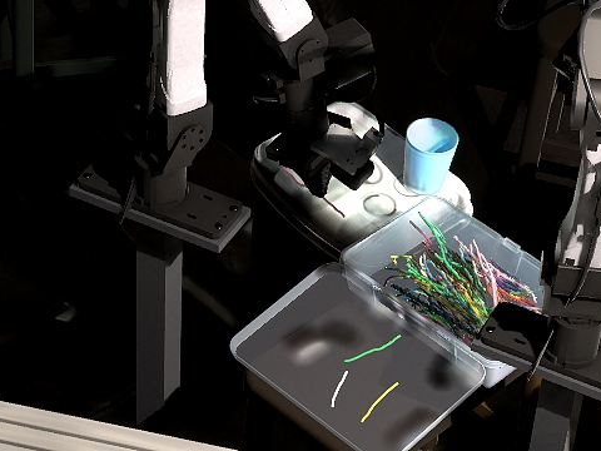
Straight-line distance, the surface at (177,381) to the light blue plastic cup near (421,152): 0.45 m.
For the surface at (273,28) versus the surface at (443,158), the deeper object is the surface at (443,158).
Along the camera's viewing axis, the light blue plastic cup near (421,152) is 2.86 m out.
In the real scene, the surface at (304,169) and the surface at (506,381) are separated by 0.37 m, point to point.
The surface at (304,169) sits 2.60 m from the camera.
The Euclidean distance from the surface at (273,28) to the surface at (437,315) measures 0.46 m.
